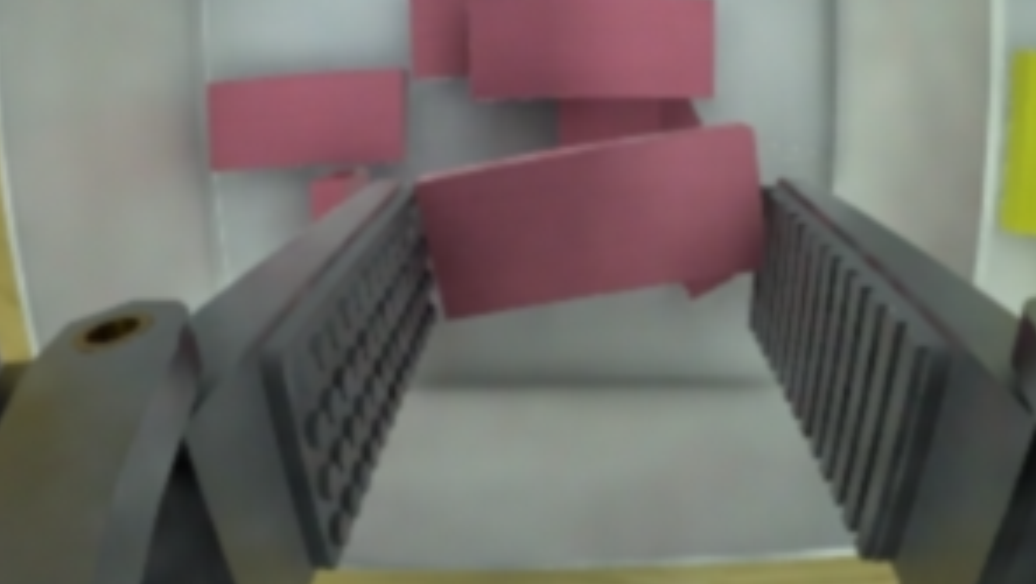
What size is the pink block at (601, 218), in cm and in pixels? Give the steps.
Real size ~ 4.5 cm
Opposite edges: (427, 247), (759, 193)
Apparent size = sqrt((759 - 427)**2 + (247 - 193)**2) = 336 px
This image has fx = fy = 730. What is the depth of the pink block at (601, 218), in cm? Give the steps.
Depth = focal length * real size / apparent size = 730 * 4.5 / 336 = 9.8 cm
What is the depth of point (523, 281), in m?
0.098
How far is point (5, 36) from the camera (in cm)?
7.7
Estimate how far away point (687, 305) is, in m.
0.167
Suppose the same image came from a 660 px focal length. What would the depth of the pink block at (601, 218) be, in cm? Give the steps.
Depth = focal length * real size / apparent size = 660 * 4.5 / 336 = 8.8 cm
